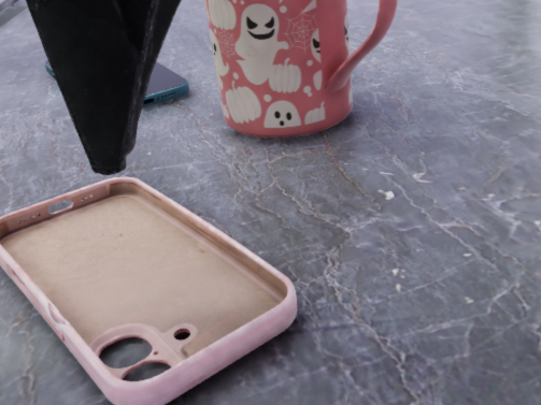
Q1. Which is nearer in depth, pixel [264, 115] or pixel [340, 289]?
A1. pixel [340, 289]

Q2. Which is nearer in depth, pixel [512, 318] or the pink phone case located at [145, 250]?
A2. pixel [512, 318]

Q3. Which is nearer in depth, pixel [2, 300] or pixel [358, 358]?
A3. pixel [358, 358]

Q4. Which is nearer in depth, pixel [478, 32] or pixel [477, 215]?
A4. pixel [477, 215]

